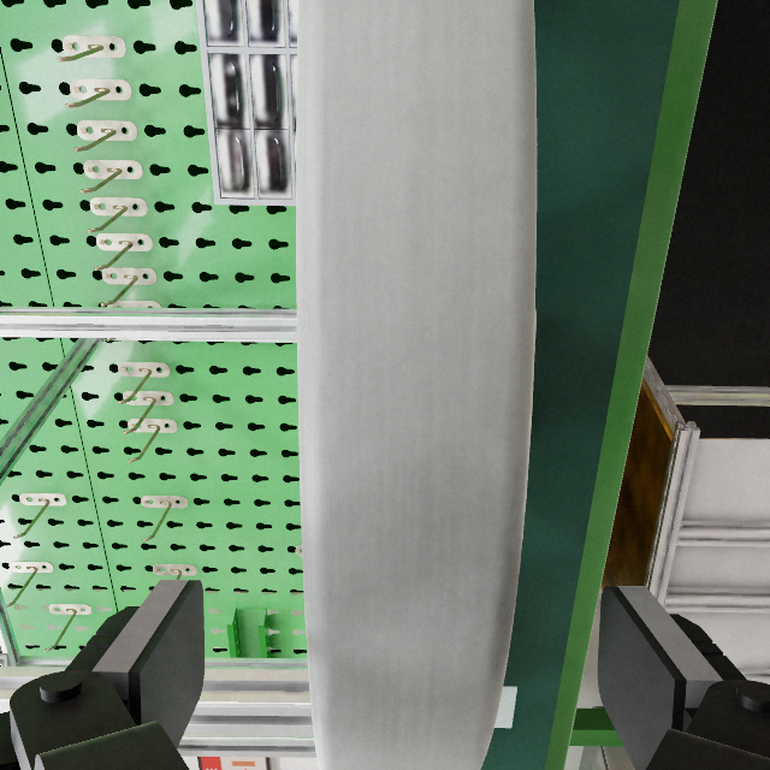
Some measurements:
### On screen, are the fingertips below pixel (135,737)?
no

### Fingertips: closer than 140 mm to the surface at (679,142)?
no

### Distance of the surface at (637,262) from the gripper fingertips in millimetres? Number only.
243

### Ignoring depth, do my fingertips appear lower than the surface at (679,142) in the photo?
yes

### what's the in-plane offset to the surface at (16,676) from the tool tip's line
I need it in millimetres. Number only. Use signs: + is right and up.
-165, -111

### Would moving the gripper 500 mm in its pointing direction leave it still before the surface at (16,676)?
no

